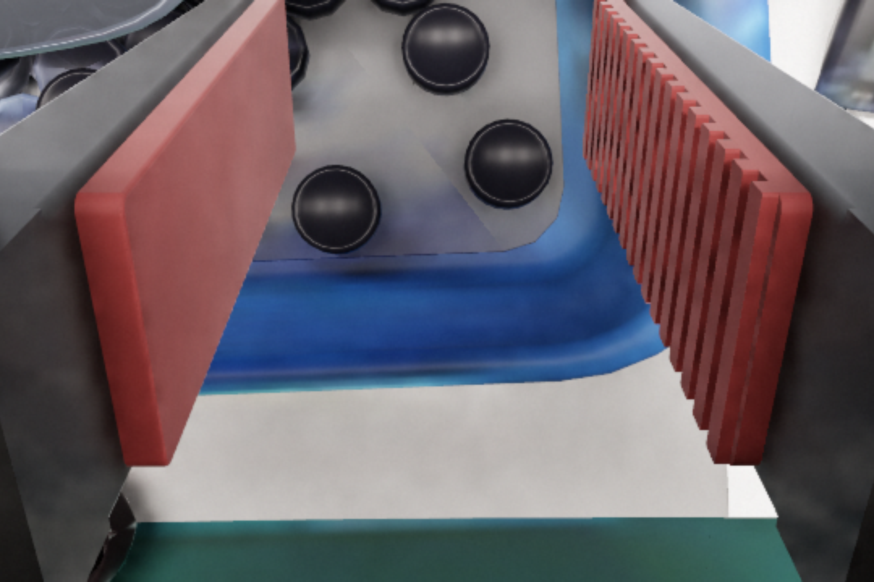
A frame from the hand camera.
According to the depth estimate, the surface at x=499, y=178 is 0.169 meters from the camera.
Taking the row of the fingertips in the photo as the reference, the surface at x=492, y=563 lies below it.
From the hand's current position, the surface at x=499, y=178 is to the right.
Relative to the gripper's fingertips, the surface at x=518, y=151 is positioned 0.015 meters to the right, 0.025 meters down and 0.041 meters forward.
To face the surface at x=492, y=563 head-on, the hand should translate 0.010 meters to the right and 0.098 meters down.
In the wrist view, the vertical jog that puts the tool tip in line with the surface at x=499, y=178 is 0.029 meters down.
